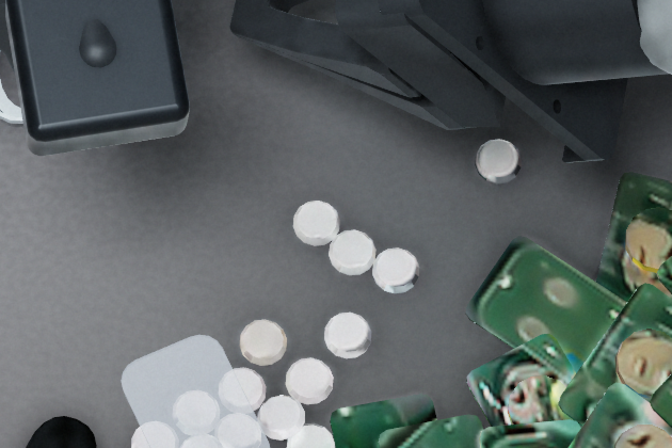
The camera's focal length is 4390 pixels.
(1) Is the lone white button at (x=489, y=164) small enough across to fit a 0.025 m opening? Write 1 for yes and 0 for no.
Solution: 1
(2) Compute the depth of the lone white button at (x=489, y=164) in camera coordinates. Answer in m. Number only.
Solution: 1.28
